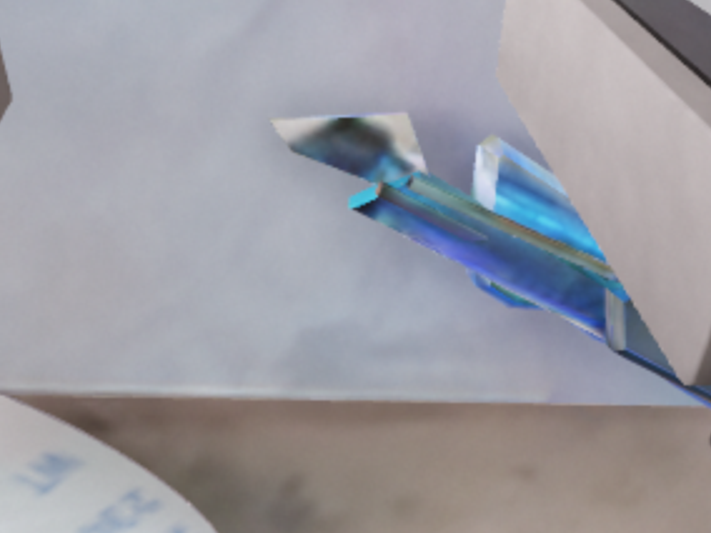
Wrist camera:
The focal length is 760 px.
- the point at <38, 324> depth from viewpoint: 166 millimetres.
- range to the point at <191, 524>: 207 millimetres.
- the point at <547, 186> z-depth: 168 millimetres.
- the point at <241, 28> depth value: 146 millimetres.
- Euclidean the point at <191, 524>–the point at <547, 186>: 125 millimetres.
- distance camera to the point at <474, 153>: 169 millimetres.
